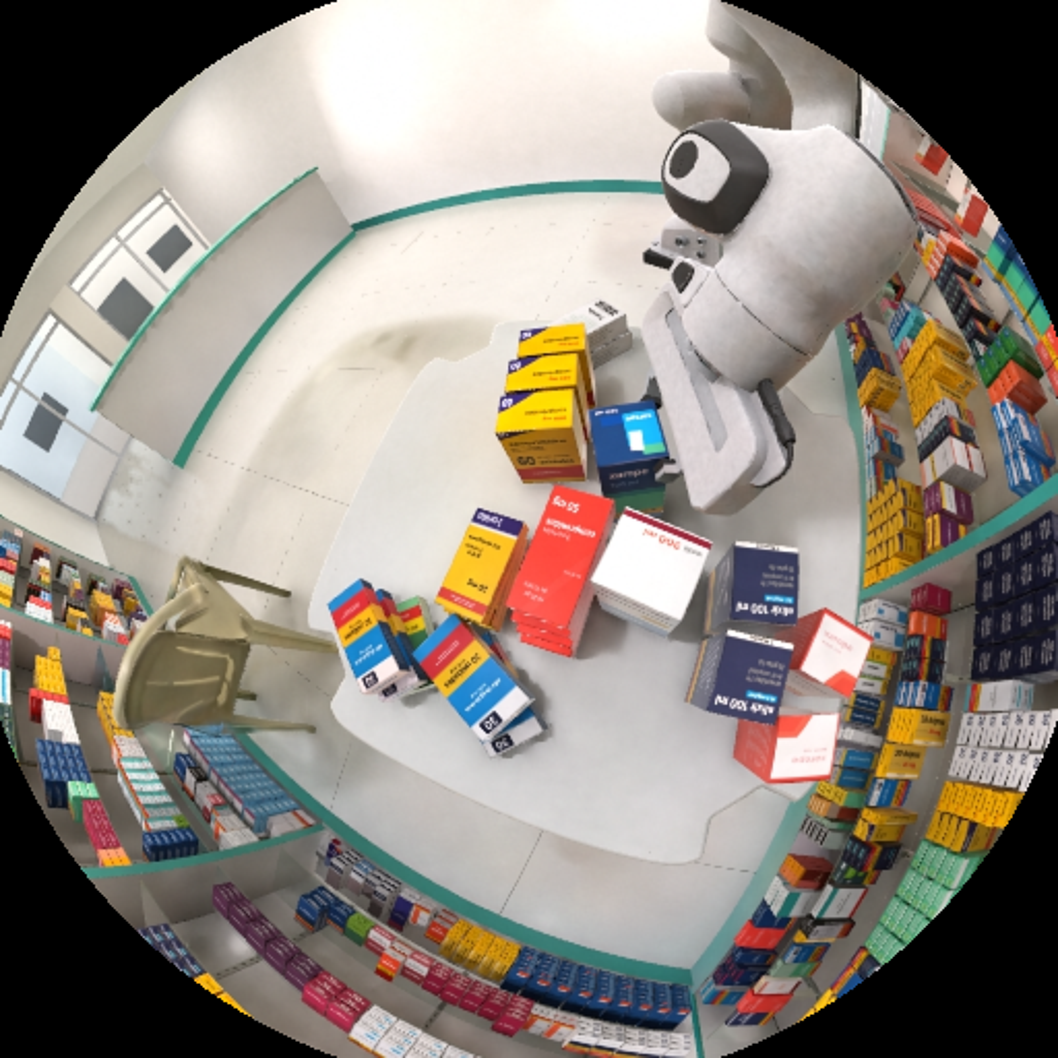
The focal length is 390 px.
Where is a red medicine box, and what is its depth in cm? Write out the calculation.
Location: (563, 540)
Endpoints: (538, 619), (586, 491)
Span in pixels = sqrt((586 - 538)^2 + (619 - 491)^2) = 137 px
Real span: about 12.0 cm
Depth = focal length * real span / span in pixels = 390 * 12.0 / 137 = 34.2 cm
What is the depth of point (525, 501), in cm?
49.3
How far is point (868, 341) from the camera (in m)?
1.033
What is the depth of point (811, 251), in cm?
12.2
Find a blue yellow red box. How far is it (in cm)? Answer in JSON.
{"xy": [503, 697], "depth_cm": 36.2}
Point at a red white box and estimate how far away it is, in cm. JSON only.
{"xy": [773, 749], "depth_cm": 22.7}
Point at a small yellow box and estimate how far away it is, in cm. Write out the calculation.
Location: (459, 594)
Endpoints: (460, 613), (504, 517)
Span in pixels = sqrt((504 - 460)^2 + (613 - 517)^2) = 106 px
Real span: about 11.3 cm
Depth = focal length * real span / span in pixels = 390 * 11.3 / 106 = 41.6 cm
